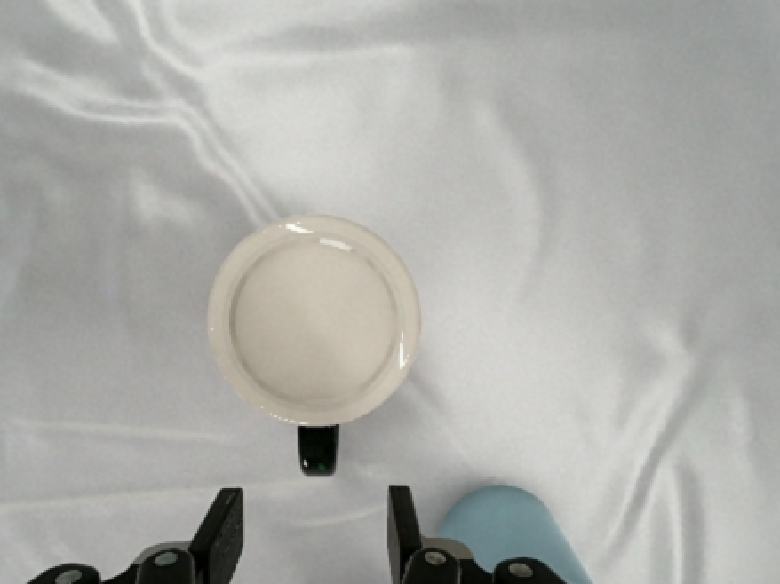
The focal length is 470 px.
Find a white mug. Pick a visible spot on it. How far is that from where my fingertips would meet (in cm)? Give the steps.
Where the fingertips would meet: pixel (316, 512), depth ≈ 15.7 cm
White mug: pixel (315, 293), depth ≈ 19.0 cm
Forward = object depth - fingertip depth = 19.0 - 15.7 = 3.3 cm
Right of the fingertips ≈ -0.4 cm
Down from the fingertips ≈ -7.5 cm
Straight-line distance = √(forward² + right² + down²) = √(3.3² + (-0.4)² + (-7.5)²) = 8.2 cm
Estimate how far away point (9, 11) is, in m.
0.257
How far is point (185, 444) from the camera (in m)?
0.282
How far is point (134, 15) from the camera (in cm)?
25.7
